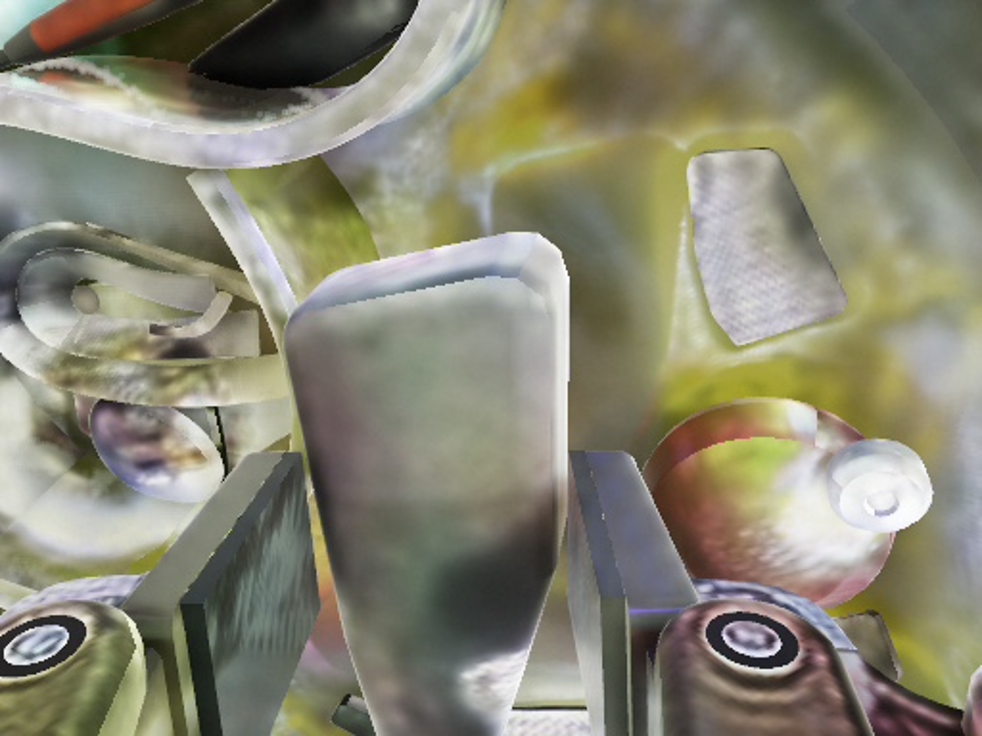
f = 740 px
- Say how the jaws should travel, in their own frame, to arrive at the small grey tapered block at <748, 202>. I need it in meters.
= right 0.050, up 0.040 and forward 0.040
